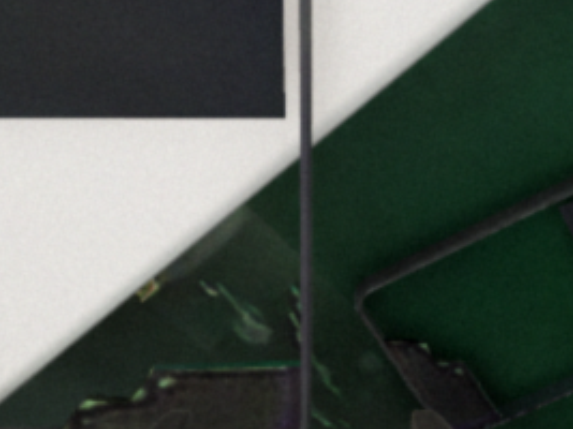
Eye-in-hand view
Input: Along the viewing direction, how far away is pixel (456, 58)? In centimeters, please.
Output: The depth is 26.3 centimeters.
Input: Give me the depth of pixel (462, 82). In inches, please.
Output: 10.5 inches, roughly.
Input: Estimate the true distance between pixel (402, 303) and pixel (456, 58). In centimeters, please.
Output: About 8.8 centimeters.
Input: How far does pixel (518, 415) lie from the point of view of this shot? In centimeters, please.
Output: Roughly 31.9 centimeters.
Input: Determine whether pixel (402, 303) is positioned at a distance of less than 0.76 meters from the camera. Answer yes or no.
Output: Yes
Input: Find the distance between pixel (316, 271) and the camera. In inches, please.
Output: 11.8 inches, roughly.
